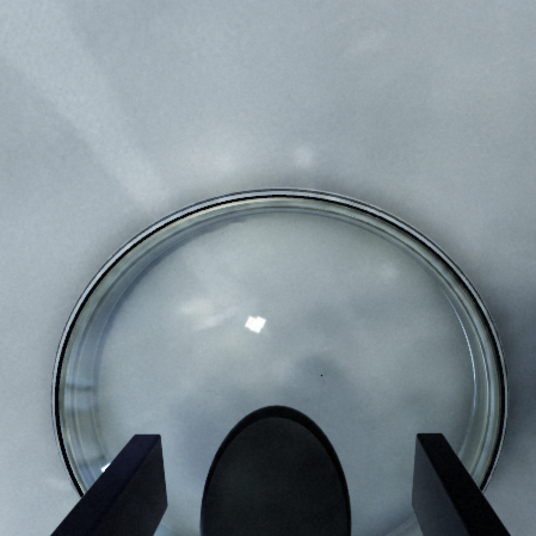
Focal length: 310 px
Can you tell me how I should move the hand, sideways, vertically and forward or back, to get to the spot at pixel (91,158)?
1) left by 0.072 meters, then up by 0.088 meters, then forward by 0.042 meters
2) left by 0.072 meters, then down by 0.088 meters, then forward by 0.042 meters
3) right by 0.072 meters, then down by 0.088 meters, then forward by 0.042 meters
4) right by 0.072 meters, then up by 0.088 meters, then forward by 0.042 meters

1

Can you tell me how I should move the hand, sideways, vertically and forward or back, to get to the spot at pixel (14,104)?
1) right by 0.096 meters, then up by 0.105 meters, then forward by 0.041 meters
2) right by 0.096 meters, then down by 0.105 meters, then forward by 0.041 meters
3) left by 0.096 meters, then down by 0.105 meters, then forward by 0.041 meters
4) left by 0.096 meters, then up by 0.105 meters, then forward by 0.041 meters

4

